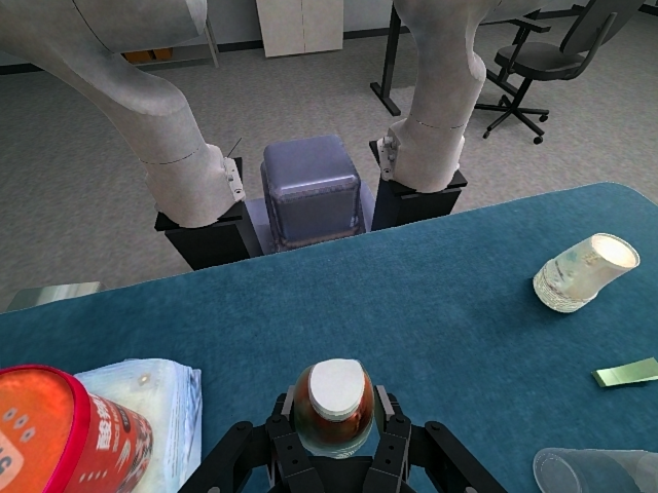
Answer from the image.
the cup at (608,262) distance from viewpoint (centimetres): 34
the surface at (424,50) distance from lens (centimetres): 41
distance the cup at (608,262) to the surface at (426,142) (centimetres): 33
